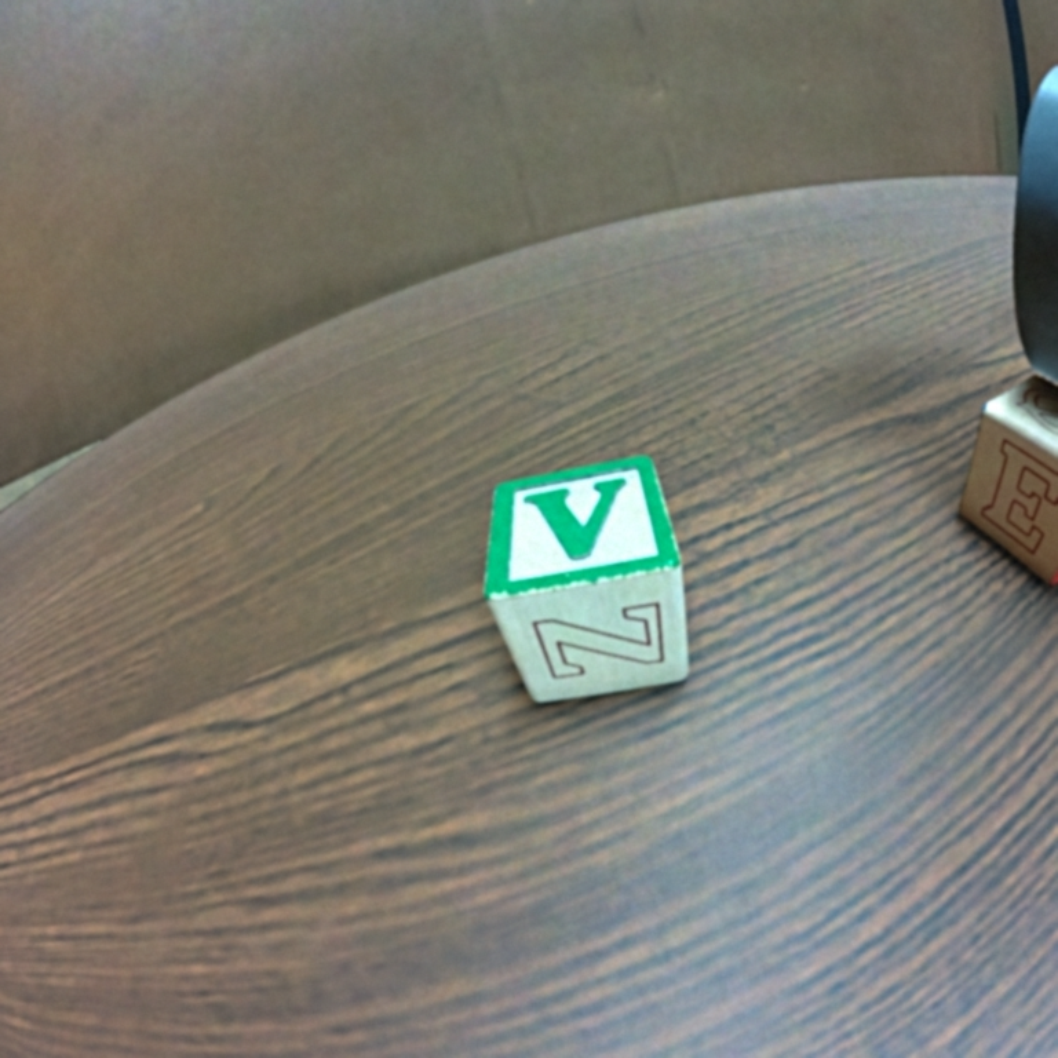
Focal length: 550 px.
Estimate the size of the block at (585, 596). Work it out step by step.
Real size ~ 4.0 cm
Opposite edges: (563, 471), (603, 692)
Size in pixels = sqrt((603 - 563)**2 + (692 - 471)**2) = 225 px
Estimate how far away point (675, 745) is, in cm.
8.5
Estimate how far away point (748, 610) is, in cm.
10.2
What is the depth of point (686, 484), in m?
0.137
